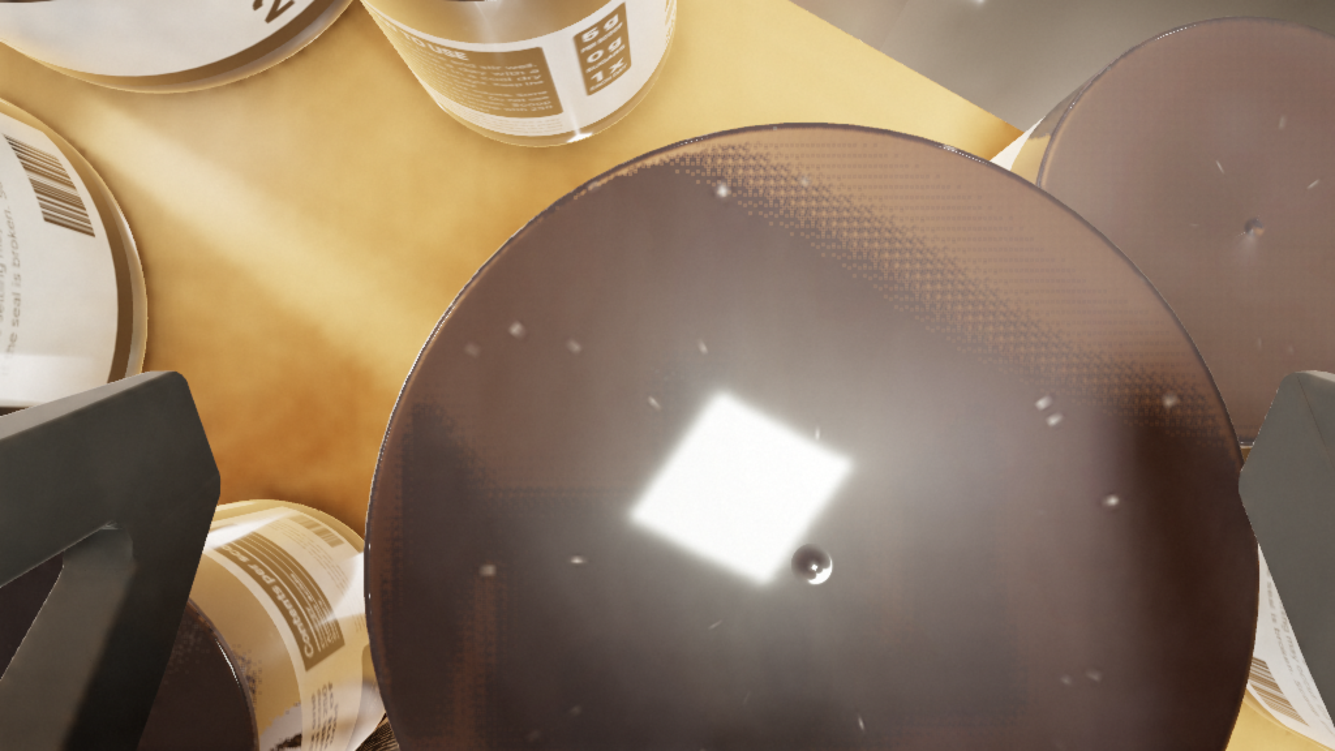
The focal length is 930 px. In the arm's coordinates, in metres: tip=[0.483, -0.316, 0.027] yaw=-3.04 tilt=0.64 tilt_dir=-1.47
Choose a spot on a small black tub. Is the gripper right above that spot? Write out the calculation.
Small black tub: at (563, 68)
Spot straight below the gripper: (712, 425)
Gap right in the image ≈ -0.034 m
Gap up in the image ≈ 0.094 m
Image right, in the arm's axes = (cos(yaw), sin(yaw)) = (cos(-3.04), sin(-3.04)) = (-0.995, -0.101)
Image up, in the arm's axes = (-sin(yaw), cos(yaw)) = (0.101, -0.995)
Move = gap right * image right + gap up * image up = -0.034 * (-0.995, -0.101) + 0.094 * (0.101, -0.995) = (0.043, -0.090) m
New position = tip + move = (0.483, -0.316) + (0.043, -0.090) = (0.526, -0.406) m
Length of the move = sqrt(0.043^2 + (-0.090)^2) = 0.100 m
Lined up (within 0.02 m)? 0.100 >= 0.02, so no
